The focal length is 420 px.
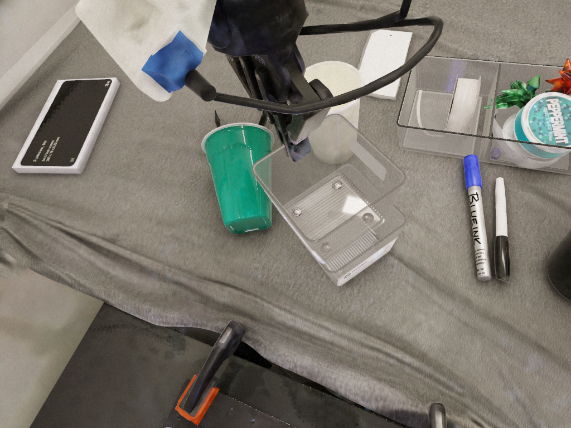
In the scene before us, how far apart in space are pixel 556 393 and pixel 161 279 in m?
0.449

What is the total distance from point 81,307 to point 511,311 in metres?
1.047

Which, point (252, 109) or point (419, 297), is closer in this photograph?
point (419, 297)

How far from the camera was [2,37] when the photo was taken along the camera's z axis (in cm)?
76.0

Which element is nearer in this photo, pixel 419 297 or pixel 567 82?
pixel 419 297

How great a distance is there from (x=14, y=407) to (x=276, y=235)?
908 millimetres

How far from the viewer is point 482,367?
434 mm

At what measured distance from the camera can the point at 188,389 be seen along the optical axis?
0.449 m

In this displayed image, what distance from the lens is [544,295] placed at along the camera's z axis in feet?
1.499

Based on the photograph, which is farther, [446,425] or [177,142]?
[177,142]

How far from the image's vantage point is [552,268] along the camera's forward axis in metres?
0.446

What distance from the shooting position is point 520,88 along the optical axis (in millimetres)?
537

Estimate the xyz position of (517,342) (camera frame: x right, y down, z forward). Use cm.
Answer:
(23.8, 13.2, 43.3)

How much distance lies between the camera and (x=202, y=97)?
0.199 m

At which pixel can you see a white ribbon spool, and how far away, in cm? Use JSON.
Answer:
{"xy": [458, 108], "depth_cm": 51.1}

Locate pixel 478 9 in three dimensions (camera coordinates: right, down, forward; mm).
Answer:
(314, -334, 687)

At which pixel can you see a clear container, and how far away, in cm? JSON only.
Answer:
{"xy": [378, 179], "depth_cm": 39.2}

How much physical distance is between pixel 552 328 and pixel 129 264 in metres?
0.501

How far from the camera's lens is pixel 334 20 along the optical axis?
735mm

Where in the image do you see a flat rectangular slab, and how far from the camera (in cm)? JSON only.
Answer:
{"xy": [76, 111], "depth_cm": 71.2}
